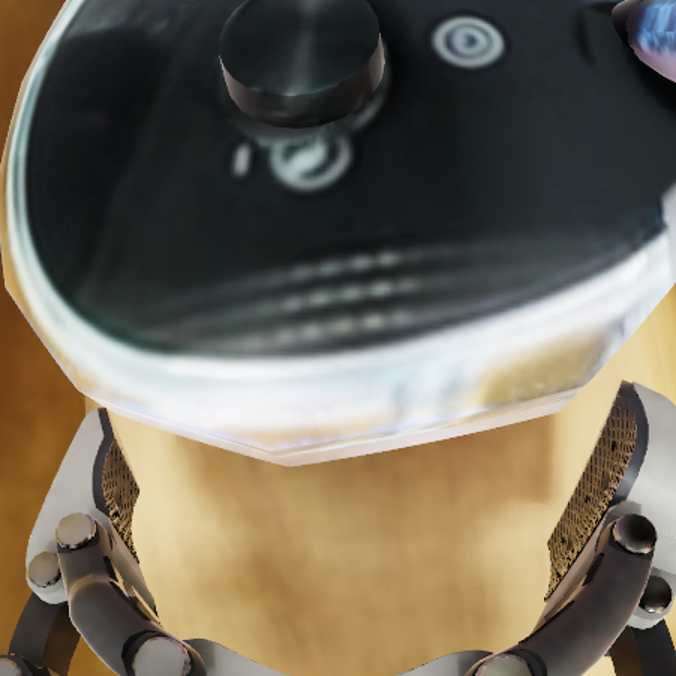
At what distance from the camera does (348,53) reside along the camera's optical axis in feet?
0.217

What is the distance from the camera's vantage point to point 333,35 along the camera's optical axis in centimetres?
6.7

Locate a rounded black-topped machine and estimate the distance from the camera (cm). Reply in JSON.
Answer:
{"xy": [436, 164], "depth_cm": 7.1}

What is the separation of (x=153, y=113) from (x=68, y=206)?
2.2 centimetres

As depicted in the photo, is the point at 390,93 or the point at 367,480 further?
the point at 367,480

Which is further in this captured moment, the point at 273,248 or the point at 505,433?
the point at 505,433

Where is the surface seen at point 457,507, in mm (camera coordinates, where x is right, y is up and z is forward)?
(39, -56, 153)

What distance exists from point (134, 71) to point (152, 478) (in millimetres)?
132

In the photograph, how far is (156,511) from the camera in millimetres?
159

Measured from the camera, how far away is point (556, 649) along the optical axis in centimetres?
5.2

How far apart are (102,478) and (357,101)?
0.090 m

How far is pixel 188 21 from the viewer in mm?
78

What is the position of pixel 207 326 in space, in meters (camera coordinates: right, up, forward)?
(-0.019, 0.002, 0.070)

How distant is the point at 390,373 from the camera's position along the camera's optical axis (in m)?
0.068

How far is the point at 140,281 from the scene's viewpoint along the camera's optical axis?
7.2cm

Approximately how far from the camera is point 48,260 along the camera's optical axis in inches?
2.89

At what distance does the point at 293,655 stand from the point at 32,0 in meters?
0.242
